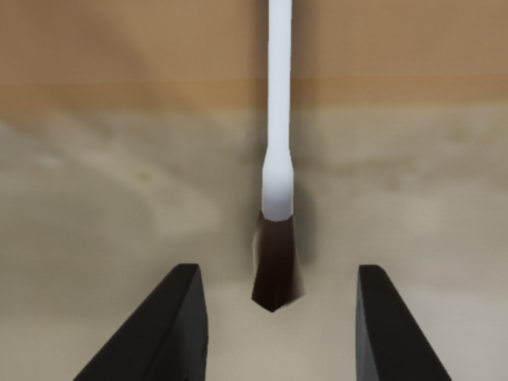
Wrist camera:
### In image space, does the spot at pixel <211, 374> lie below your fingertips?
yes

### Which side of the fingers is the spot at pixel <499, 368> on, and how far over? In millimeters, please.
right by 38mm

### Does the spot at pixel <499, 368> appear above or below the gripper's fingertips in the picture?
below

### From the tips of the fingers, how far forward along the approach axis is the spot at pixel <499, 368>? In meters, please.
0.010m

